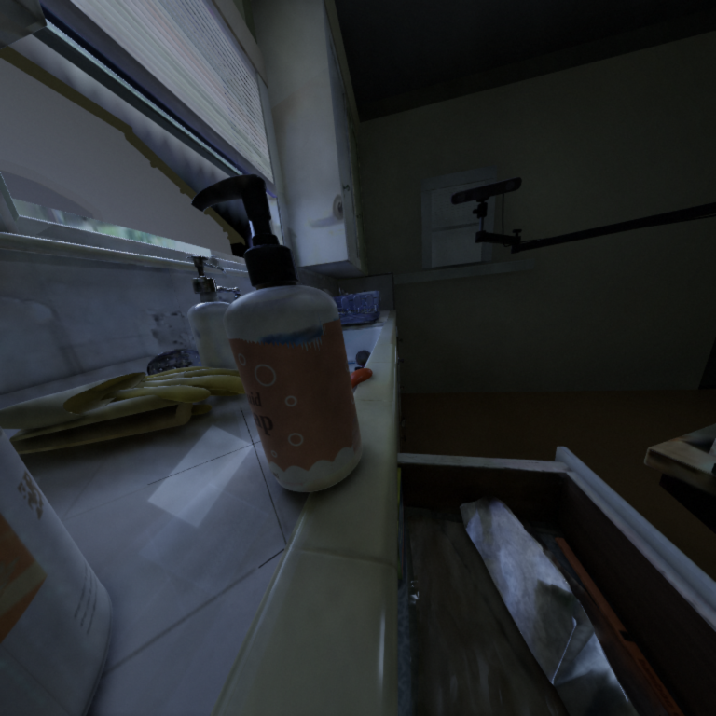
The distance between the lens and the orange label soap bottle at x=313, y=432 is 11.9 cm.
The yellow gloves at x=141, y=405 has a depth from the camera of 19.9 cm.
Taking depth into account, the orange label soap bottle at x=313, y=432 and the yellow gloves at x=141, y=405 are 19.4 cm apart.
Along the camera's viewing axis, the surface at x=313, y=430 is 11.9 cm out.
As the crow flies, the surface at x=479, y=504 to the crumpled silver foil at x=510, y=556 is 5.7 cm.
